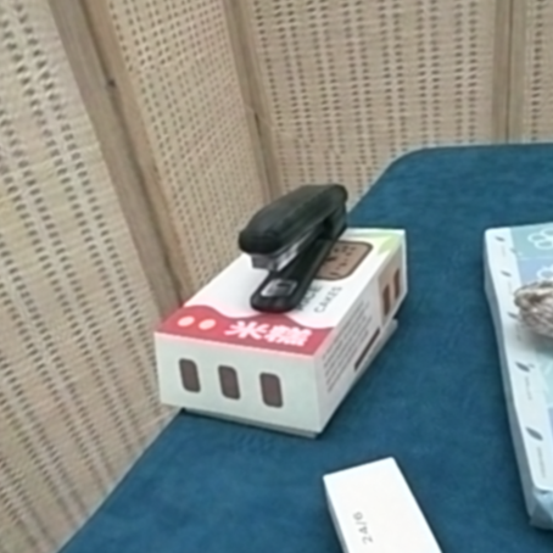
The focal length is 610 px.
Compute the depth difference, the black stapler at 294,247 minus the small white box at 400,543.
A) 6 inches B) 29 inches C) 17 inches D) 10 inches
A)
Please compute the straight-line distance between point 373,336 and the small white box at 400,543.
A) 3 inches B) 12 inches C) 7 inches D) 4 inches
C)
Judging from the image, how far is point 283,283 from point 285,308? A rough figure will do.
1 inch
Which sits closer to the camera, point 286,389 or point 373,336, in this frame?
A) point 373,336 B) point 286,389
B)
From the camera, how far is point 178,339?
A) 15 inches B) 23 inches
A)
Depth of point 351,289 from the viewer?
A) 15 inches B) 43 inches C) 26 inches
A)
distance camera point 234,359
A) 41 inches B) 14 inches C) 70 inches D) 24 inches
B)
